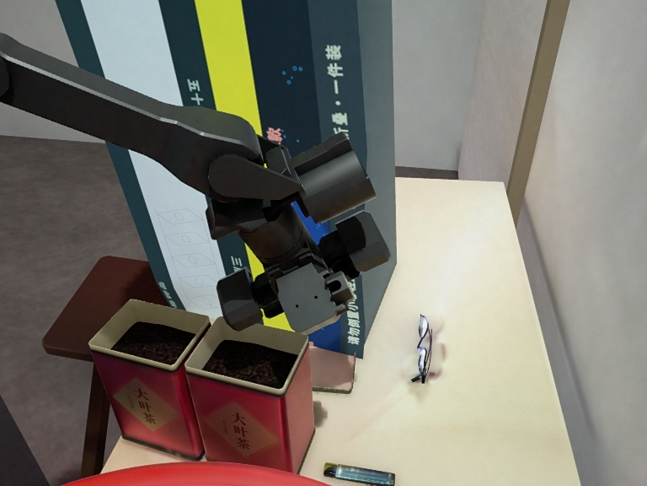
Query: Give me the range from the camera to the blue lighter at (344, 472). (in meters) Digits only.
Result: 0.679
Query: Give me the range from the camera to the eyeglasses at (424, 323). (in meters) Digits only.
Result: 0.884
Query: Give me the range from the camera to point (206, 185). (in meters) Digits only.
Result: 0.434
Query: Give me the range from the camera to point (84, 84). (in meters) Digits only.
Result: 0.389
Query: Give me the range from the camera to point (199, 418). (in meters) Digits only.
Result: 0.653
